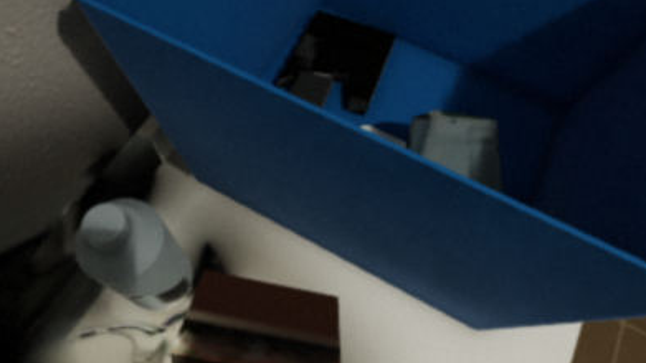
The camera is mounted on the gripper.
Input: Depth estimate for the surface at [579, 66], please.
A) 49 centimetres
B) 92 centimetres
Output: A)
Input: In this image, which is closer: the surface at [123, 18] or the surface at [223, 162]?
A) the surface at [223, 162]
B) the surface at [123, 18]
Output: B)
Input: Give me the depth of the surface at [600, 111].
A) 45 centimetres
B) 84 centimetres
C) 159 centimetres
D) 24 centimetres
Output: A)
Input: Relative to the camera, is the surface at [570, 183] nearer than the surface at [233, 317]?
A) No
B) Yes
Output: A)
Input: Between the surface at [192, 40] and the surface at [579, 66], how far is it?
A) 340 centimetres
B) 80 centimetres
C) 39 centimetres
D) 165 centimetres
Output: C)
